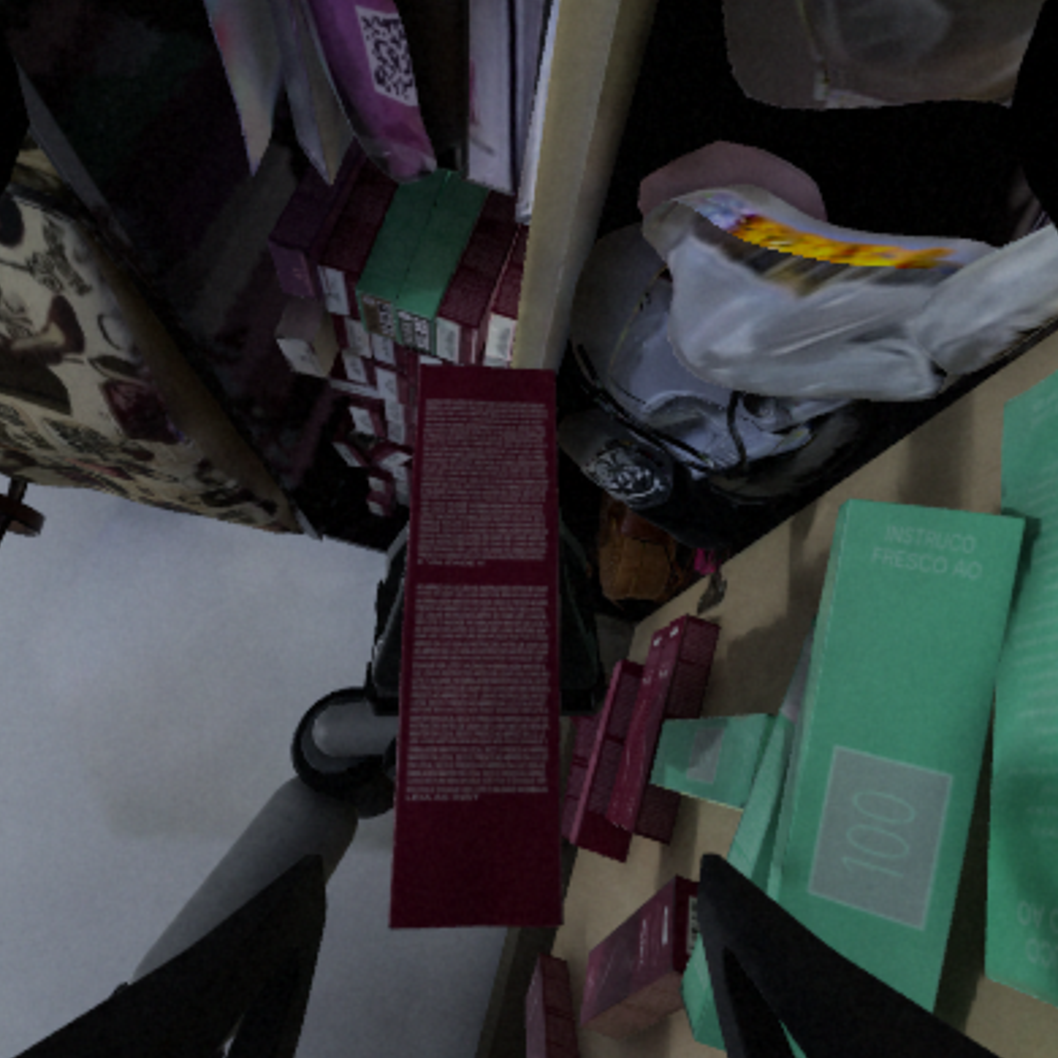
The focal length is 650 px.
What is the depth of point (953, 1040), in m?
0.068
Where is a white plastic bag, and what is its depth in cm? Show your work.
Pixel: (736, 237)
Edge pixels: (648, 243), (1022, 341)
Apparent size = sqrt((1022 - 648)^2 + (341 - 243)^2) = 387 px
Actual size: about 15.9 cm
Depth = focal length * actual size / apparent size = 650 * 15.9 / 387 = 26.7 cm
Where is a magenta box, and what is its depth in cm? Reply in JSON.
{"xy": [690, 657], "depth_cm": 51.4}
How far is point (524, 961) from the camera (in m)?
0.746
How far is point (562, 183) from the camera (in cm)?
25.5
